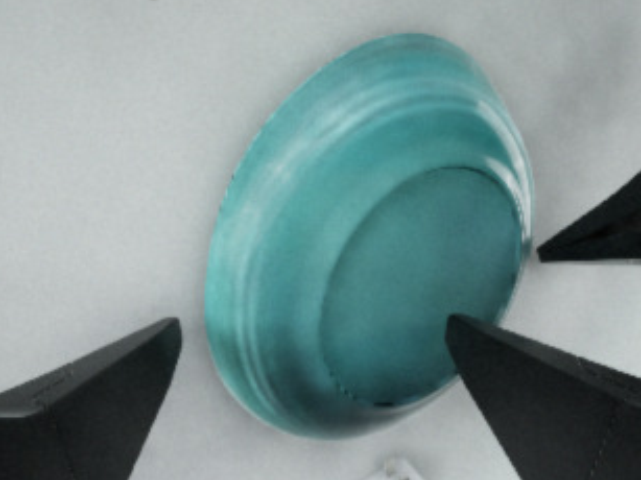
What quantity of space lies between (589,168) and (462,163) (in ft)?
0.46

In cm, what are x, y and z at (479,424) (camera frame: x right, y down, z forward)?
(11.5, 13.9, 24.7)

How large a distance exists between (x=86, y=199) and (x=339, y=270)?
0.08 m

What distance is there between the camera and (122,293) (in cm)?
10.1

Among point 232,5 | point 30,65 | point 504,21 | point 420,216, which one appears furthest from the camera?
point 504,21

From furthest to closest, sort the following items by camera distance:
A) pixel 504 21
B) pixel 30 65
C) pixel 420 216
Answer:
pixel 504 21
pixel 420 216
pixel 30 65

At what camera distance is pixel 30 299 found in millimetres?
89

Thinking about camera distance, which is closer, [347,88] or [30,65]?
[30,65]

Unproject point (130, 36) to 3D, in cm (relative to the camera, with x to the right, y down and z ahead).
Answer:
(-5.2, -5.3, 8.8)

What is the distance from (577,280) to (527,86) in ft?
0.51

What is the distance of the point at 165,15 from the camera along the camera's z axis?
9.1 centimetres

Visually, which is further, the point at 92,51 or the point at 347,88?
the point at 347,88

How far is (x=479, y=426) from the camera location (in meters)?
0.25

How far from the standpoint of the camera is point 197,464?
0.13m

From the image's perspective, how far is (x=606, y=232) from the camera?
0.17 metres

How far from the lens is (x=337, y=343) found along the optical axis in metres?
0.12

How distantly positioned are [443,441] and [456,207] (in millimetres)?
186

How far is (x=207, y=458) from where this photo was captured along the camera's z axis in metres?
0.14

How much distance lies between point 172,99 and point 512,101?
14.9cm

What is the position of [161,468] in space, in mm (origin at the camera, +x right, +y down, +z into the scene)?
(-68, 97, 125)

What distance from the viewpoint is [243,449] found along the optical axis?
5.65 inches

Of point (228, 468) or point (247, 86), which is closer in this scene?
point (247, 86)

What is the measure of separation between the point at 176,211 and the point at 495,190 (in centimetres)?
12.0
